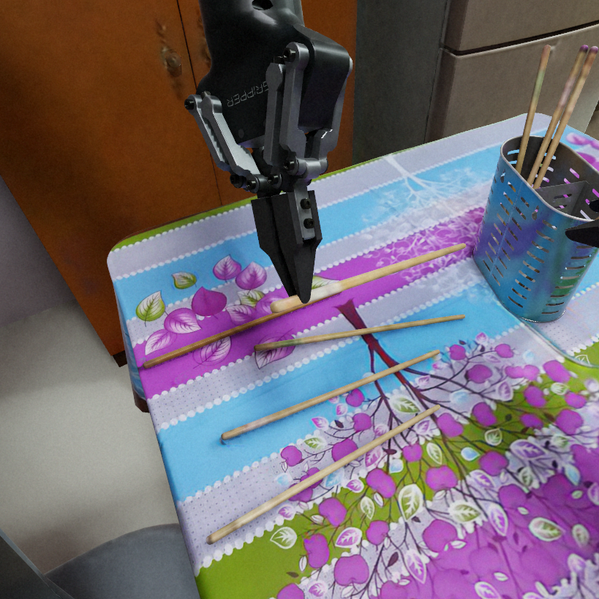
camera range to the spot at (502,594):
31.2 centimeters
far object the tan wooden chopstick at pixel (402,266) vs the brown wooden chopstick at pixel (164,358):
the brown wooden chopstick
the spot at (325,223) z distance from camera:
63.0 centimeters
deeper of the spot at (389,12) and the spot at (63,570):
the spot at (389,12)
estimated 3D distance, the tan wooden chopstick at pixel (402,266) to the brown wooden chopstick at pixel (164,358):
27.9 centimeters
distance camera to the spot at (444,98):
102.4 centimeters
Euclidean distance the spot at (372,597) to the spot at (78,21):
95.7 centimeters
